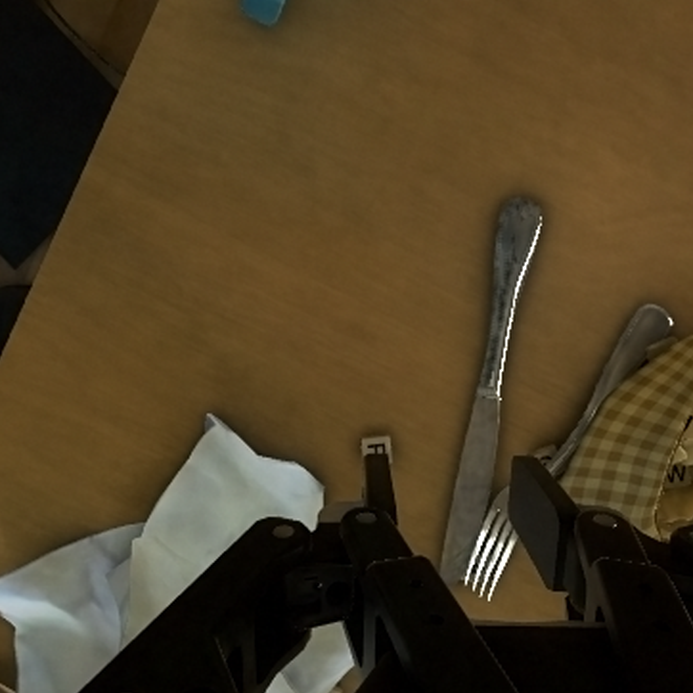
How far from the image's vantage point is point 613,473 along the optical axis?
0.303m

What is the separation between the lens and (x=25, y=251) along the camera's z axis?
3.552 ft

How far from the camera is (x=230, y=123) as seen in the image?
327 millimetres

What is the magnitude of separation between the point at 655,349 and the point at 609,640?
28.5cm

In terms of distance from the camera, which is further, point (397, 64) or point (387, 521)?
point (397, 64)

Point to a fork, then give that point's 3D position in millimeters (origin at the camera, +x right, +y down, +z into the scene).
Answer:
[646,318], at (187, -17, 330)

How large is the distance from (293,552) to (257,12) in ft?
0.991

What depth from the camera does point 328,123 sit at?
32.7 cm

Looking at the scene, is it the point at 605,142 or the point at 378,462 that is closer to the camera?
the point at 378,462

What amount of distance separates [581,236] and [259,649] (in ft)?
1.007

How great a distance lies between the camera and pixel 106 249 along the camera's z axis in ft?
1.092

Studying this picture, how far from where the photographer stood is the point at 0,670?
353 millimetres

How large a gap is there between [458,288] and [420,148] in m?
0.089

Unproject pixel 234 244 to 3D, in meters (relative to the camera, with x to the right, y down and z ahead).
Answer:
(-0.070, -0.064, 0.333)

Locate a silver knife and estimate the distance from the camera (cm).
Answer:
(515, 230), 32.4 cm

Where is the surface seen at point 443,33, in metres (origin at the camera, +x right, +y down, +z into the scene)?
(0.059, -0.188, 0.324)

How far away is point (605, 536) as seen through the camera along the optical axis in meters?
0.111

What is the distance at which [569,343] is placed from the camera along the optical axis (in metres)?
0.337

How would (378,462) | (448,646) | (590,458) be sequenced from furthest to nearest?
(590,458)
(378,462)
(448,646)
